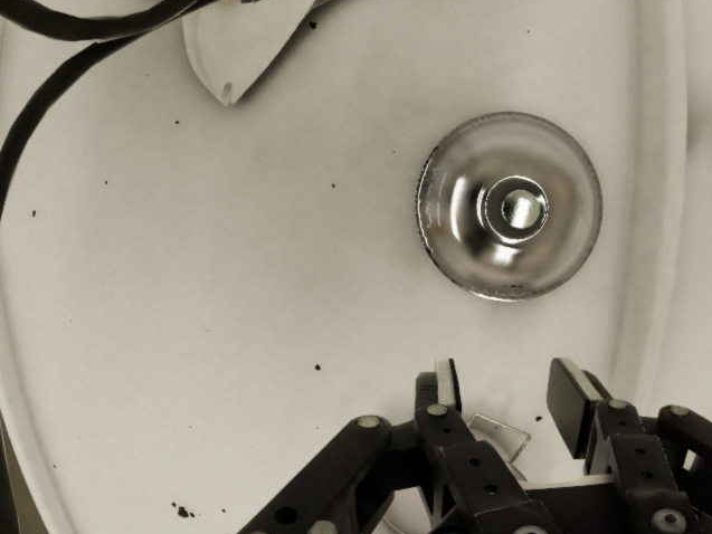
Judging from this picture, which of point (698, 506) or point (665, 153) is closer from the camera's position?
point (698, 506)

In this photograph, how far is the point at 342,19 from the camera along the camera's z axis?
8.30 inches

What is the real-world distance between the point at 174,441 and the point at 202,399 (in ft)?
0.15

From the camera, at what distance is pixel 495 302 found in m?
0.22

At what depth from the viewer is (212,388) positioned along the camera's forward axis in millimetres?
258

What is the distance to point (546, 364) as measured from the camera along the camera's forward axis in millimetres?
225

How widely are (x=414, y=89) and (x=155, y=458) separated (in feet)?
0.93

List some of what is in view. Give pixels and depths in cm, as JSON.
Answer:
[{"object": "pot lid", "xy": [472, 196], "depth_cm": 20.5}]

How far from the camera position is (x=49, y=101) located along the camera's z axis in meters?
0.09

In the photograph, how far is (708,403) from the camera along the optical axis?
21.8cm

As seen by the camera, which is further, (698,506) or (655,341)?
(655,341)

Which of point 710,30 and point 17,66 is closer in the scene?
point 710,30

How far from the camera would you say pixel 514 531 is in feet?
0.20

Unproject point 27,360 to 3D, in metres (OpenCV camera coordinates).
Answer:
(-0.257, 0.063, 0.282)

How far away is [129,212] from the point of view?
9.71 inches

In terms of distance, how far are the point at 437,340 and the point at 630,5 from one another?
0.702ft

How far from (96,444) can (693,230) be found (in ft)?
1.39

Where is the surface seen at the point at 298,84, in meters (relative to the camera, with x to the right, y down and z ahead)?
(-0.031, -0.094, 0.220)
